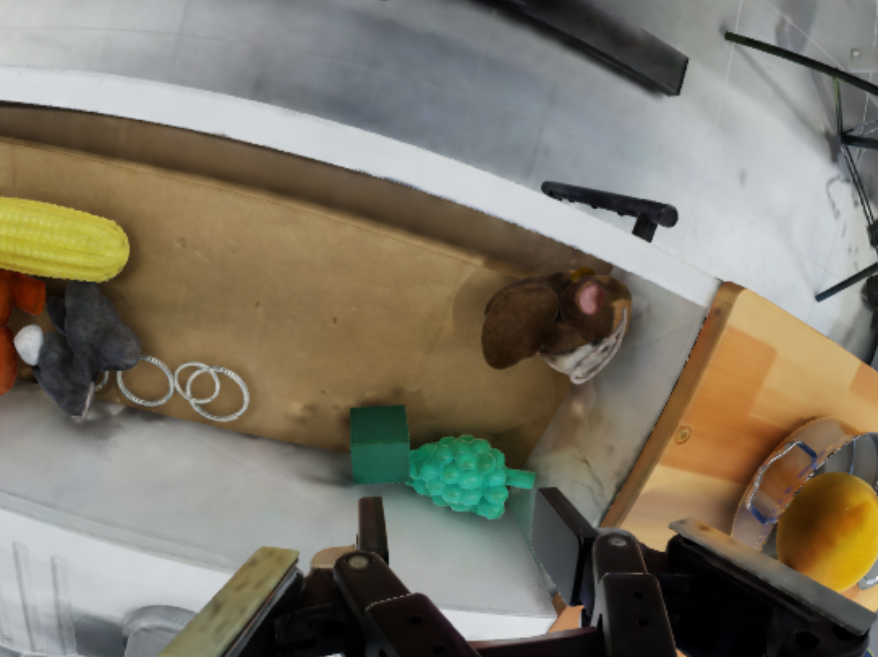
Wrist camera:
Which one's closer to the fingers, the toy grapes or the gray plush toy at (110,351)?
=> the toy grapes
Point (117,131) is how far from the camera?
=> 198 mm
how far away is the yellow long toy at (38,251) from the camera in this shot
=> 188 mm
For the yellow long toy at (38,251), give the up-or-down offset from the gripper's boresight in the wrist image.
=> up: 89 mm
how far forward along the gripper's pointing direction is the brown toy at (545,316) relative to the finger tips
=> 55 mm
